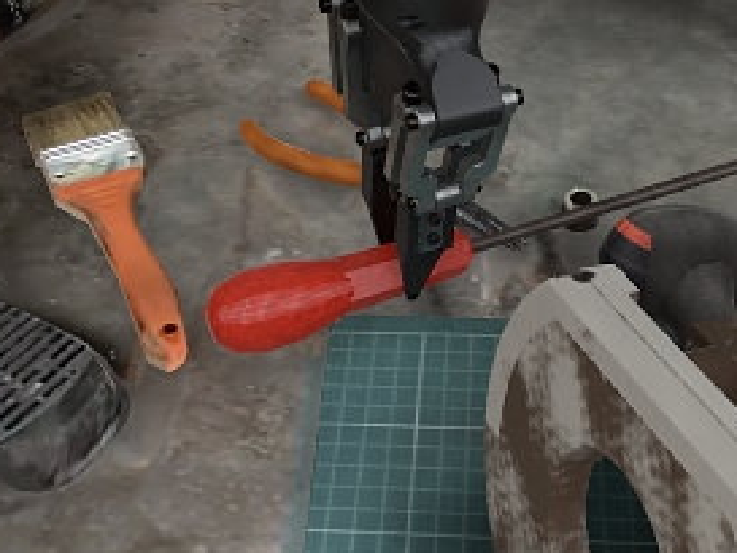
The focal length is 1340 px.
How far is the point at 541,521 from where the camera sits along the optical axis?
17.51 inches

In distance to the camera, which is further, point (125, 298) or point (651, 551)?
point (125, 298)

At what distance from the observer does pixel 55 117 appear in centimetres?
70.2

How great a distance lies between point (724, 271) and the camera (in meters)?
0.518

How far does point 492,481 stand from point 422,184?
10.9 cm

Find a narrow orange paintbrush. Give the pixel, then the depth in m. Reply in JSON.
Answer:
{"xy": [98, 157], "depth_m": 0.670}

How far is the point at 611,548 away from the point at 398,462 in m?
0.091

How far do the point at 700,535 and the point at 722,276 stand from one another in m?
0.185

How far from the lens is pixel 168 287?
0.608 metres

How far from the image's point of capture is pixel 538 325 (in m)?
0.428

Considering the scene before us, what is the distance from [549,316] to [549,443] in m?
0.043

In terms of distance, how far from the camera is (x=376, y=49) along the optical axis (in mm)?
488

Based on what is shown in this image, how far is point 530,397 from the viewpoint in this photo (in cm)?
44.0

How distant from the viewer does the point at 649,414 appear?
0.369 m

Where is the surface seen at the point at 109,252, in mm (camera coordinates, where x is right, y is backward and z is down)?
(-122, -628, -11)

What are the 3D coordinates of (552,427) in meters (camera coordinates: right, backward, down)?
(0.059, -0.428, 0.048)

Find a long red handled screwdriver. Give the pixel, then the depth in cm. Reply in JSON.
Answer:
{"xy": [265, 322], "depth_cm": 52.3}
